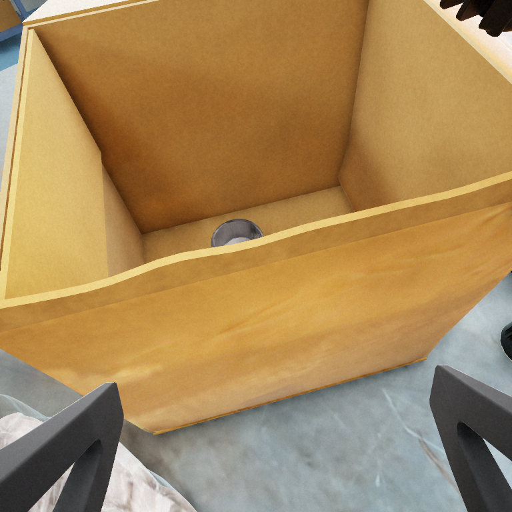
Q: I need to line up with pixel column 45, row 155. How far sideways?
A: 128 mm left
Q: I need to line up with pixel column 371, row 47. How far sideways?
A: 88 mm right
Q: I need to line up with pixel column 361, row 99. How far sideways?
A: 92 mm right
Q: how far do the fingers have to go forward to get to pixel column 45, row 155
A: approx. 141 mm
Q: Forward distance along the gripper's axis, fingertips to pixel column 371, row 47?
A: approx. 273 mm
